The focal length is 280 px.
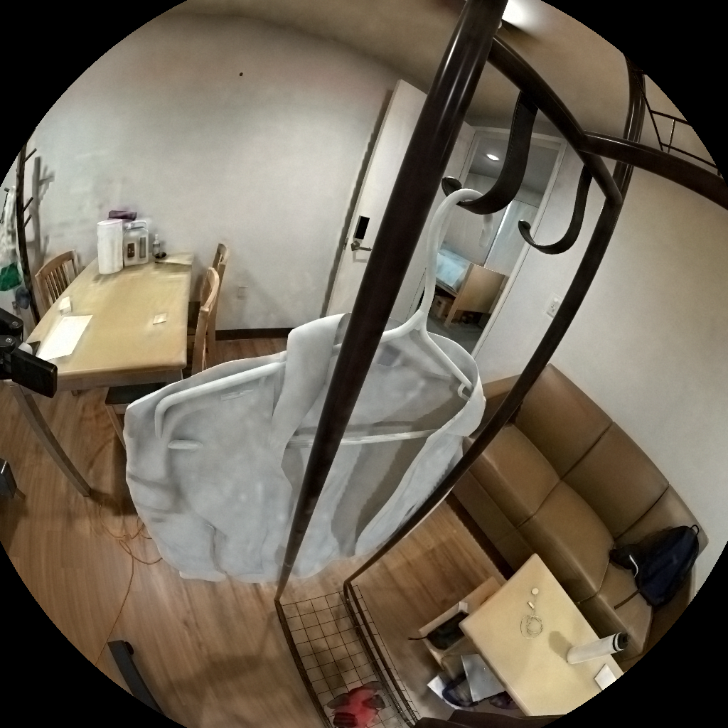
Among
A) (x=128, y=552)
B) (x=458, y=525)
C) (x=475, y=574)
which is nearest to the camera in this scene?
(x=128, y=552)

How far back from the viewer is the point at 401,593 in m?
0.989

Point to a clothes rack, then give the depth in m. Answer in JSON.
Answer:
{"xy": [439, 113], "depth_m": 0.078}

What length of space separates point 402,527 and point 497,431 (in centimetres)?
33.2

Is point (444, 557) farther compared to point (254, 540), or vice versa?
point (444, 557)

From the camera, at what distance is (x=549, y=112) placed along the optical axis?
0.088 m

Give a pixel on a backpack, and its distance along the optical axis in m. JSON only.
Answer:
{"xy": [613, 552], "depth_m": 0.803}

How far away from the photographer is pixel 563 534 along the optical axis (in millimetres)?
913

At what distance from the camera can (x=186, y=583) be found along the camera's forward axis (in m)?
0.739

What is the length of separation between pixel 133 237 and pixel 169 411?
1.702m

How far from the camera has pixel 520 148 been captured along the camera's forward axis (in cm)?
10.6

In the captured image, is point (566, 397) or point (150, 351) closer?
point (150, 351)

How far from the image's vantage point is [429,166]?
0.092 metres

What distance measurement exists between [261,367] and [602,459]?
5.983 feet

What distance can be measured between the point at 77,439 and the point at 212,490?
5.727 ft

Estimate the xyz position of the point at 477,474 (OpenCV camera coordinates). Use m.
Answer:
(0.590, 0.575, 1.292)

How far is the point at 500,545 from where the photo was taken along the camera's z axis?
1150 millimetres

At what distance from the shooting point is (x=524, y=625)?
0.552 meters

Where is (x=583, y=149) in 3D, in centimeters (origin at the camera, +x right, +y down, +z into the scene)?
(14.7, -14.3, 10.5)
